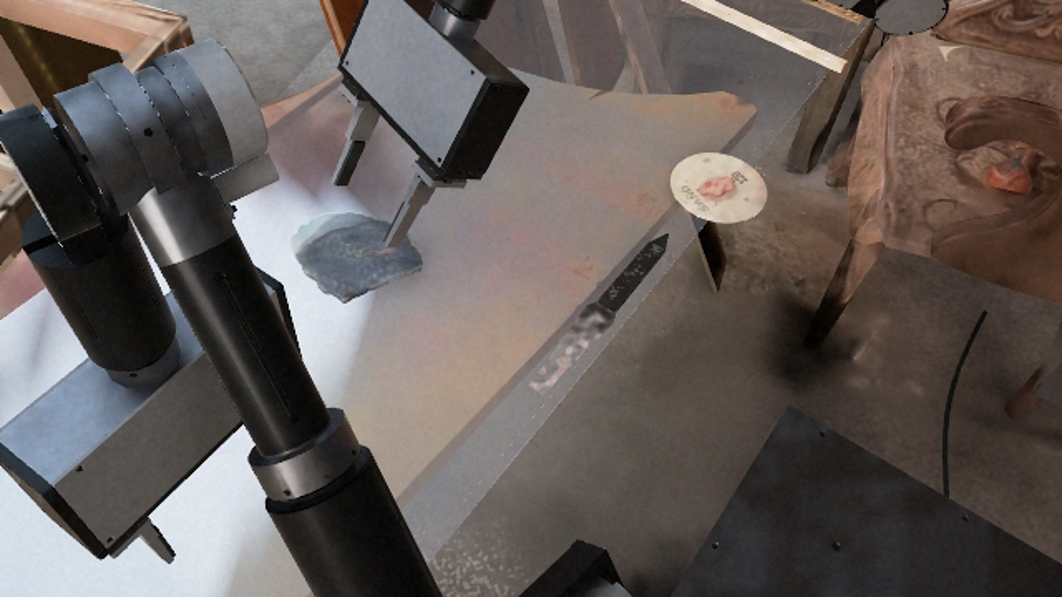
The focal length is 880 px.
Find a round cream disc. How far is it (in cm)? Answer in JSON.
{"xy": [716, 208], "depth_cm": 82.8}
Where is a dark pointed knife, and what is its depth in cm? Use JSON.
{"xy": [599, 312], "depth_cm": 74.5}
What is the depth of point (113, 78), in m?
0.333
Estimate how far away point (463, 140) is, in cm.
63.6
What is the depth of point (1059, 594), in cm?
112.1
